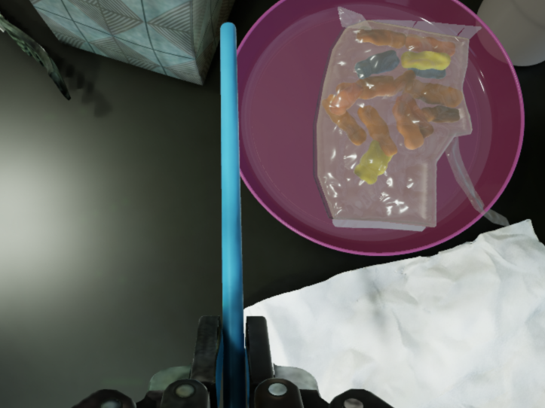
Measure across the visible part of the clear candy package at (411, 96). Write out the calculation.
Real span ≈ 13.9 cm
Endpoints: (411, 20), (411, 230)
Apparent span = 230 - 20 = 210 px
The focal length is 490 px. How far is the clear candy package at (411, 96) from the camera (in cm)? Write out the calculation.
Distance from the camera = focal length × real span / apparent span = 490 × 13.9 / 210 = 32.4 cm
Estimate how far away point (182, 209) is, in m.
0.323
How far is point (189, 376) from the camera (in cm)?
14.8
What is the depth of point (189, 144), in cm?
33.0
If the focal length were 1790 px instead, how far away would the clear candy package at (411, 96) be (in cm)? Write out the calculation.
Distance from the camera = focal length × real span / apparent span = 1790 × 13.9 / 210 = 118.5 cm
